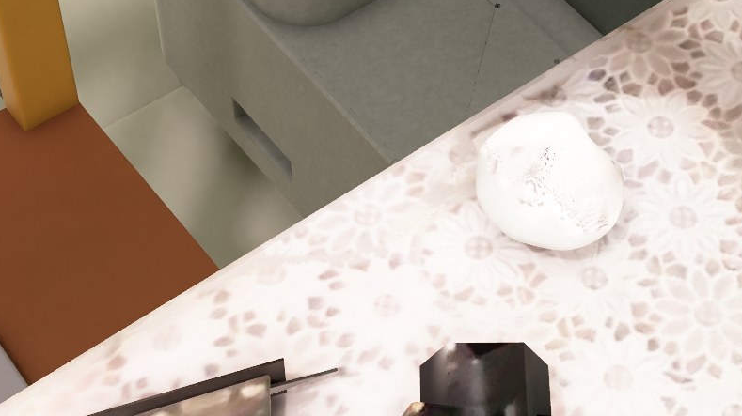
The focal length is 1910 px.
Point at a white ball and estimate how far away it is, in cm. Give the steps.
Pixel: (557, 161)
Endpoints: (496, 131), (599, 238)
Size in the image = √((599 - 496)² + (238 - 131)²) = 149 px
True size ≈ 4.7 cm
Distance = focal length · true size / size in the image = 1910 · 4.7 / 149 = 60.2 cm
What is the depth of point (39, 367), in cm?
95.9
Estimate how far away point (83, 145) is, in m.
1.047
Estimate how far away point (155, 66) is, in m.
1.643
